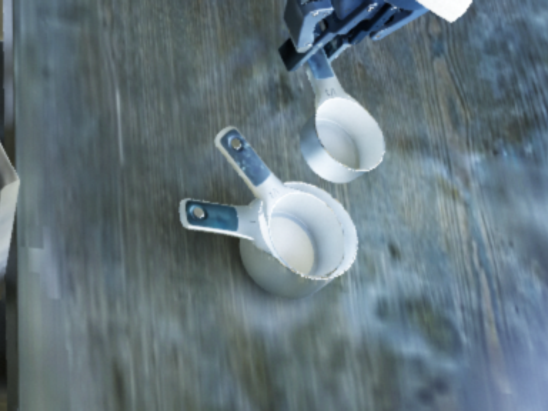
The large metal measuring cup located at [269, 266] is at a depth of 4.0 feet.
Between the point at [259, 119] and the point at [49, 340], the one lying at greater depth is the point at [259, 119].
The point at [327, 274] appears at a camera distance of 4.0 feet.
